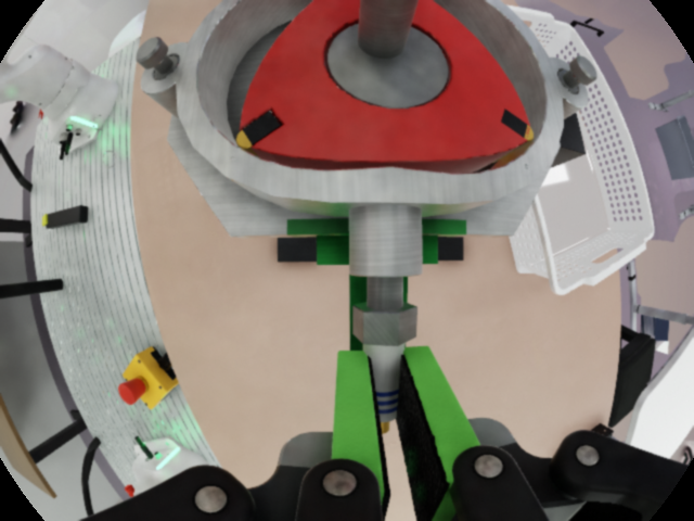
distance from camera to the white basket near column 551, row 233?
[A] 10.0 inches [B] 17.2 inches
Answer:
A
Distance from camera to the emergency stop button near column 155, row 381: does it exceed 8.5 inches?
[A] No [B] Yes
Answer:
B
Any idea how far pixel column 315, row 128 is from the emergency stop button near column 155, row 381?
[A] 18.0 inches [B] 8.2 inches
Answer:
A
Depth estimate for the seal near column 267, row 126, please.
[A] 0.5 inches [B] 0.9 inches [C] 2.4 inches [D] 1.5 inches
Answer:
C
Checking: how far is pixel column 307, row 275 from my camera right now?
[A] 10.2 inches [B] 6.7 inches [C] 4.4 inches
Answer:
A
